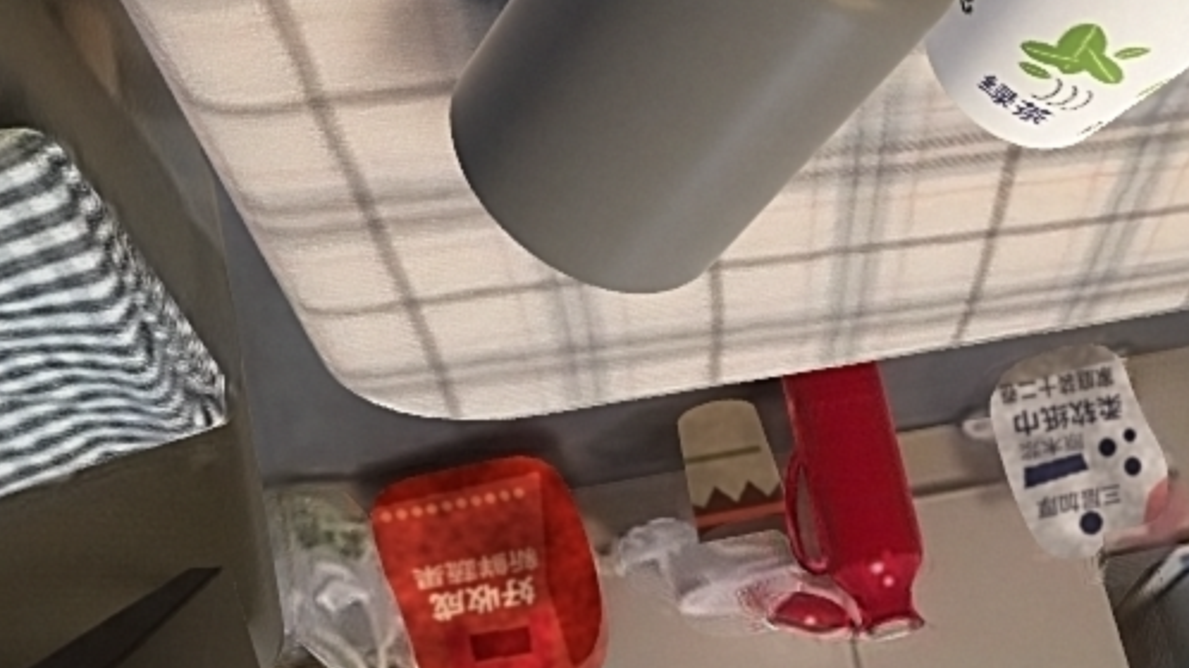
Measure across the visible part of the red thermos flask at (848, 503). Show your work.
Real span ≈ 15.0 cm
Edge pixels: (785, 519), (909, 488)
Apparent span = √((909 - 785)² + (519 - 488)²) = 128 px
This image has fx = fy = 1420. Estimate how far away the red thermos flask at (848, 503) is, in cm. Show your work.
Distance = focal length × real span / apparent span = 1420 × 15.0 / 128 = 166.4 cm
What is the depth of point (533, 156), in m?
0.29
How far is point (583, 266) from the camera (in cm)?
31.0
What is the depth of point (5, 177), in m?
0.66
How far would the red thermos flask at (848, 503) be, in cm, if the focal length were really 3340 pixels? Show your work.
Distance = focal length × real span / apparent span = 3340 × 15.0 / 128 = 391.4 cm
